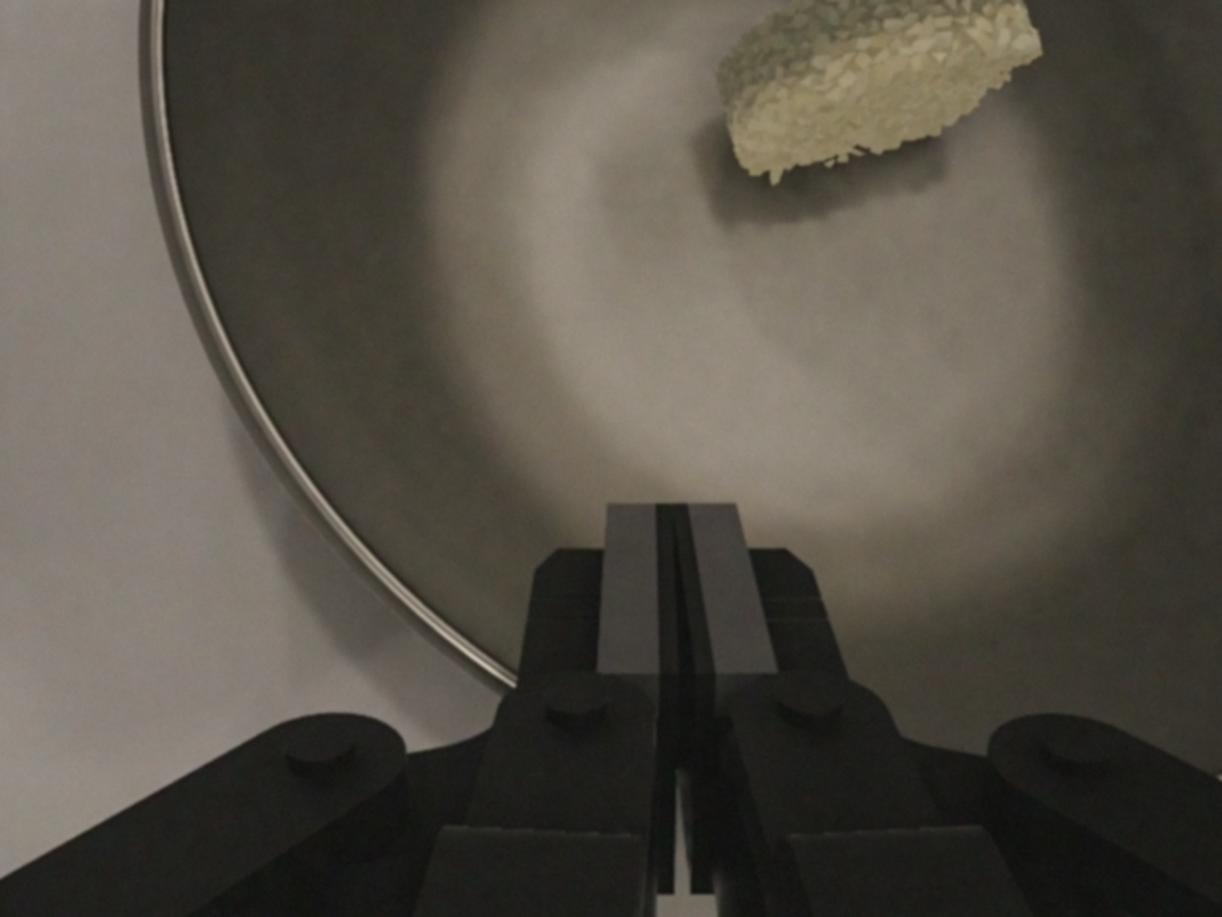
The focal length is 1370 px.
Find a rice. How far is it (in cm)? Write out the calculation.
Pixel: (912, 53)
Edge pixels: (722, 109), (1029, 22)
Size in the image = sqrt((1029 - 722)**2 + (109 - 22)**2) = 319 px
Actual size ~ 5.6 cm
Depth = focal length * actual size / size in the image = 1370 * 5.6 / 319 = 24.1 cm
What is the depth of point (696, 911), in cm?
25.4
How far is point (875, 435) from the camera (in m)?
0.271
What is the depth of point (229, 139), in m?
0.201
